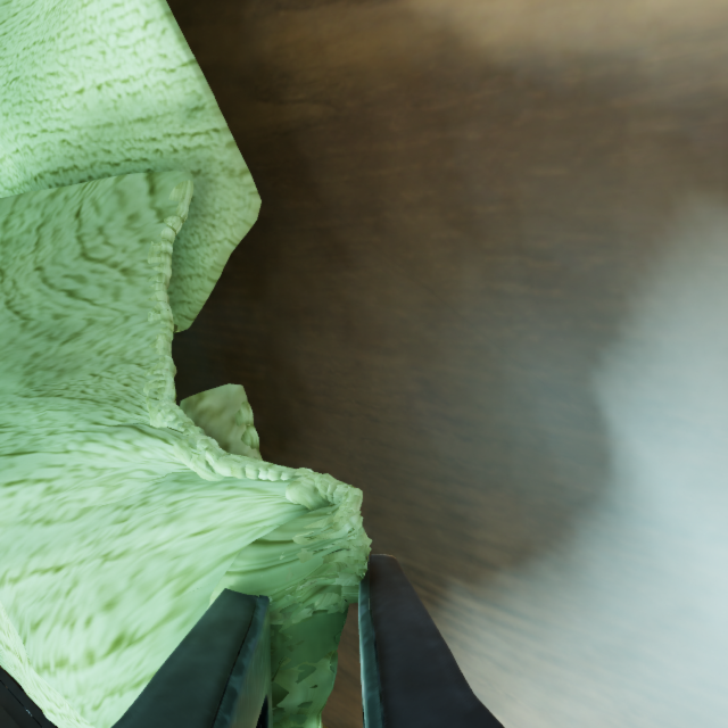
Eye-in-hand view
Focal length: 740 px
1. If I'm looking through this camera, how far away is point (x=302, y=471)? [centimeters] No need to be exact. Leave out the unit.
9
2. If I'm looking through this camera, how far away is point (x=476, y=622)? [centimeters] No need to be exact. Leave out the unit.
19
3. If I'm looking through this camera, how far away is point (x=270, y=276)? [centimeters] No need to be exact. Leave out the unit.
21
